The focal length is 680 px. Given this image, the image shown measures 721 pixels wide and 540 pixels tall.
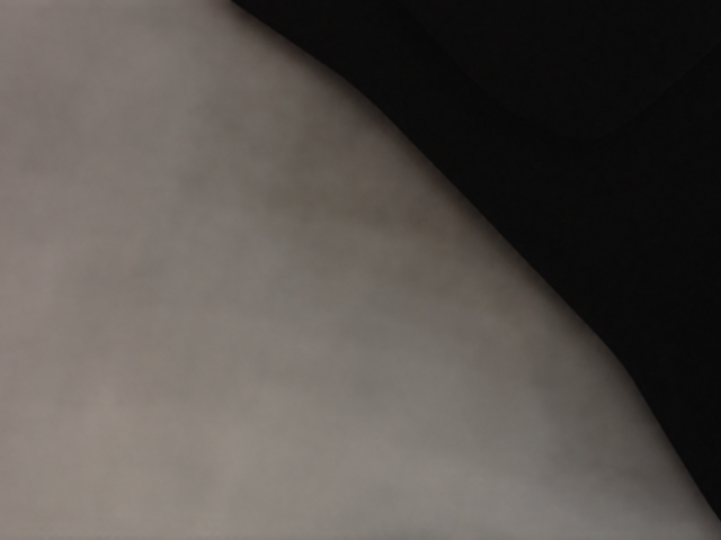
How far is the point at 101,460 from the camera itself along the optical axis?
6.93 inches

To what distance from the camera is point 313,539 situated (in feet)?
0.585

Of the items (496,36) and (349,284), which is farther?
(349,284)

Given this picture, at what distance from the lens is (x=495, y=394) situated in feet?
0.556

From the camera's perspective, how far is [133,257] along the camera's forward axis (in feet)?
0.544

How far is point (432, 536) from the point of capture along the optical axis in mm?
177

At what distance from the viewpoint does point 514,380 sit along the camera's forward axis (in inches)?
6.64

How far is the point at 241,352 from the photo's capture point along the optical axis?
169mm

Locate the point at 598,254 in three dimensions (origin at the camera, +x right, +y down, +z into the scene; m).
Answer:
(0.054, -0.003, 0.158)

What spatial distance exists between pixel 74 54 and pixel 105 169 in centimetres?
2.7

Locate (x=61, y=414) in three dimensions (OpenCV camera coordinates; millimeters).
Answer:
(-77, 37, 174)

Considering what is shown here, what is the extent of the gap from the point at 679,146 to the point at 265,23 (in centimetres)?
9.6

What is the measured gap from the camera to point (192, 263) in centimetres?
16.6

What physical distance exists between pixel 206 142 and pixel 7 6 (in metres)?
0.055

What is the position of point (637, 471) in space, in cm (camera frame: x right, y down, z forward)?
(6.9, 5.0, 17.2)

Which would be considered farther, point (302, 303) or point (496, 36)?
point (302, 303)

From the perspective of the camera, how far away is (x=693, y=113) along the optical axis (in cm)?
15.1

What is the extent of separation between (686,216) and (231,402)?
0.116 meters

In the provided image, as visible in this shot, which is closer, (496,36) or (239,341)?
(496,36)

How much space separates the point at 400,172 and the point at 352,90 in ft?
0.072
